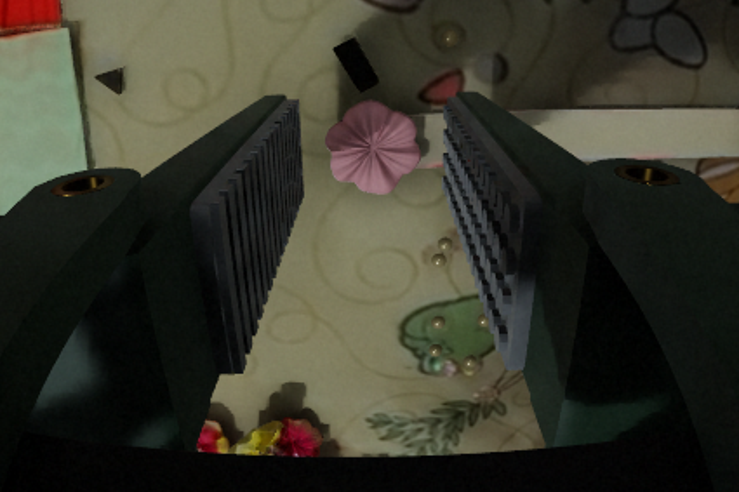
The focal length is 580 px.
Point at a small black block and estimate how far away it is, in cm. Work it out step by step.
Pixel: (355, 53)
Opposite edges: (343, 41), (369, 88)
Size in the image = √((369 - 343)² + (88 - 41)²) = 54 px
Physical size ≈ 1.4 cm
Distance from the camera = focal length × physical size / size in the image = 580 × 1.4 / 54 = 15.0 cm
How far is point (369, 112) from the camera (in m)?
0.14
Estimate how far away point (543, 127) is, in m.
0.15
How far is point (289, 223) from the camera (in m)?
0.10
